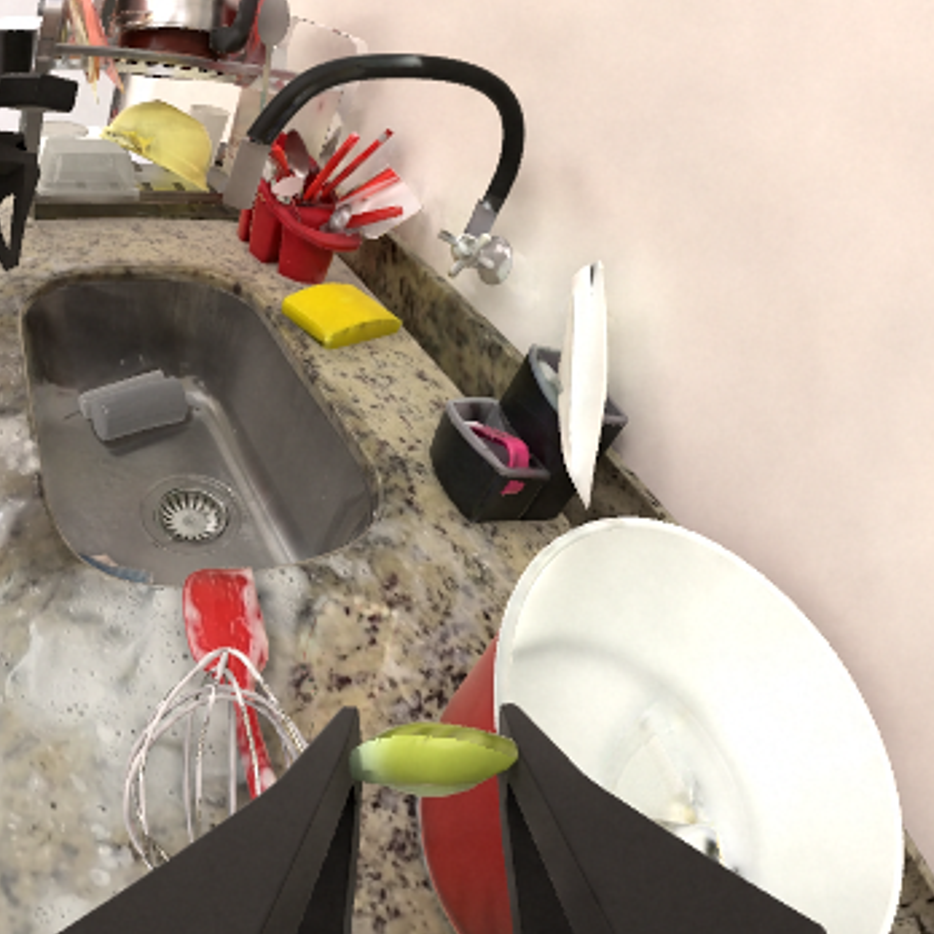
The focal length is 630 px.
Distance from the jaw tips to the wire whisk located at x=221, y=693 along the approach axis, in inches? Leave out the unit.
4.9

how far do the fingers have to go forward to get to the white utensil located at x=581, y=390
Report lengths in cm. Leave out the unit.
38.2

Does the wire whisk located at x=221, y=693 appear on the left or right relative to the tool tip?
left

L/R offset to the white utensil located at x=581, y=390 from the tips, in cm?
right: 12.4

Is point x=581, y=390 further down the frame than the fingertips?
no

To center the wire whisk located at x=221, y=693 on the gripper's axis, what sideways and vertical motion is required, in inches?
left: 3.6 / down: 3.8

